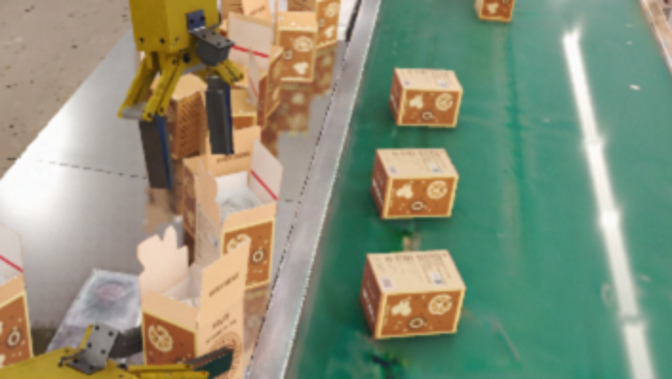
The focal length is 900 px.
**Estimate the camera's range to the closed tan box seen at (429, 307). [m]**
1.0

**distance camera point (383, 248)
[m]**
1.2

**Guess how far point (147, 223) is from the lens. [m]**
1.2

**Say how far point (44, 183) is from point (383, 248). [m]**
0.5

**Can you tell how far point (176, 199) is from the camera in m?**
1.3

